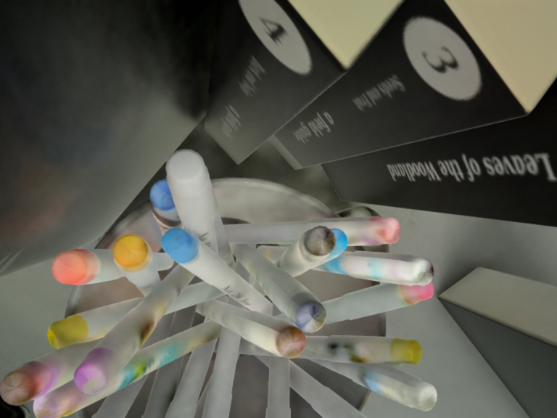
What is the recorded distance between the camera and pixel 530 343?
0.205m

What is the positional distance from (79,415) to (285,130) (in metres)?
0.134

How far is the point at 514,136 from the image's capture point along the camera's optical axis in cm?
10.9

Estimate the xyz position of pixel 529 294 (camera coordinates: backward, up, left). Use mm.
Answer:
(-227, -43, -125)

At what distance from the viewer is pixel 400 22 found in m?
0.085

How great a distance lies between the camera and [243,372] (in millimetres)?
234

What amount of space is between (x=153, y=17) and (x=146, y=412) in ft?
0.453

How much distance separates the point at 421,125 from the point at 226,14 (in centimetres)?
4.9

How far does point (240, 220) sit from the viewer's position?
251 mm

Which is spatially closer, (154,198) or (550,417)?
(154,198)

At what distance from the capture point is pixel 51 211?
0.368ft

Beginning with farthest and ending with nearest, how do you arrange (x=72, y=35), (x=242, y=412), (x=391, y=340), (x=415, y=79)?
1. (x=242, y=412)
2. (x=391, y=340)
3. (x=415, y=79)
4. (x=72, y=35)

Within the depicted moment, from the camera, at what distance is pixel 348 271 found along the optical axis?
0.161 meters

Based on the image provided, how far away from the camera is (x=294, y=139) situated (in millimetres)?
211

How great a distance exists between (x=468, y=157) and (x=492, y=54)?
0.062 meters

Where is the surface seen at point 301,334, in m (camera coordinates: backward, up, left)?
(-0.119, -0.032, -0.006)

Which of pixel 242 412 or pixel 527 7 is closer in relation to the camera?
pixel 527 7

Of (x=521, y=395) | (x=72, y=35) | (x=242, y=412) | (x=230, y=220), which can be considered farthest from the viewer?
(x=521, y=395)

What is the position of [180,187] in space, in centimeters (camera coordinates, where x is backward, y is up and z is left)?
(-10.0, 0.4, 2.0)

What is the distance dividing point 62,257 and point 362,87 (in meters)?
0.084

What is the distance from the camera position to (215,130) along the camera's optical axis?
223 mm

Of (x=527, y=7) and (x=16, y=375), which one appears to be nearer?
(x=527, y=7)

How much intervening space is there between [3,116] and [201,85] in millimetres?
109
